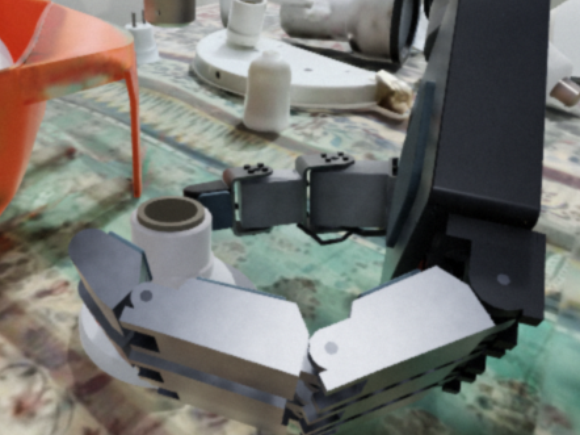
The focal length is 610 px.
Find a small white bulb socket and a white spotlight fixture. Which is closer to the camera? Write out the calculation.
Small white bulb socket: pixel (260, 92), depth ≈ 53.9 cm
White spotlight fixture: pixel (389, 12), depth ≈ 68.2 cm
Comparison: 53.9 < 68.2
Closer: small white bulb socket
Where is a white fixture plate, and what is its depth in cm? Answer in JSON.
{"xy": [315, 80], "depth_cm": 60.3}
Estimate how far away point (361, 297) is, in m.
0.19
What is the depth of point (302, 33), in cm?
77.0
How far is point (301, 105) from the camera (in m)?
0.60
